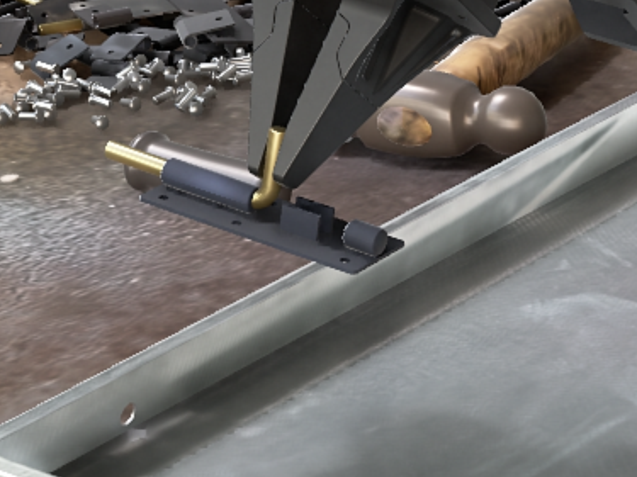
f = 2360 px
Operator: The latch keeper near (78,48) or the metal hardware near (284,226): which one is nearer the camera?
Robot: The metal hardware.
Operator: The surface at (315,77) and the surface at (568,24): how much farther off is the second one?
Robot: 388 millimeters.
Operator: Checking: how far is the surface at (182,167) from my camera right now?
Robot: 696 millimeters.
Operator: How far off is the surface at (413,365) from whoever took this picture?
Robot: 769 millimeters.
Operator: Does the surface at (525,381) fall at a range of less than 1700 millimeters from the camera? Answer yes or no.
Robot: Yes.
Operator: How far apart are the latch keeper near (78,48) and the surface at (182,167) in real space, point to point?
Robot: 421 millimeters.
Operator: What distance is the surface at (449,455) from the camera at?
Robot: 708 millimeters.
